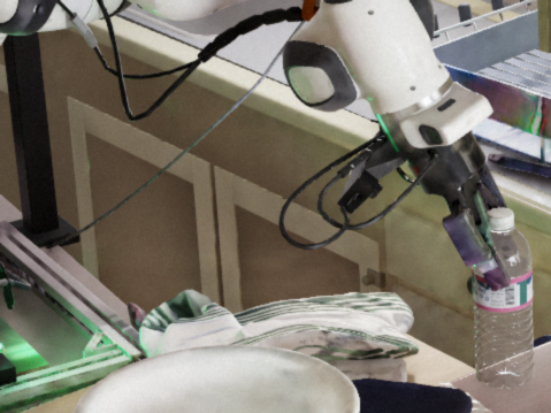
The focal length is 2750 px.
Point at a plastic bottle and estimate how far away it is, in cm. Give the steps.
Position in the image: (515, 350)
Opposite edges: (501, 230), (504, 386)
Apparent size = √((504 - 501)² + (386 - 230)²) = 156 px
Actual size ≈ 17.3 cm
Depth = focal length · actual size / apparent size = 2750 · 17.3 / 156 = 305.0 cm
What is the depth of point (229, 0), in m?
2.980
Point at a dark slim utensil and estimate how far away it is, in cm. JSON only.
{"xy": [502, 161], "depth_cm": 391.9}
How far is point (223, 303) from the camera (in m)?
4.604
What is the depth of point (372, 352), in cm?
329.9
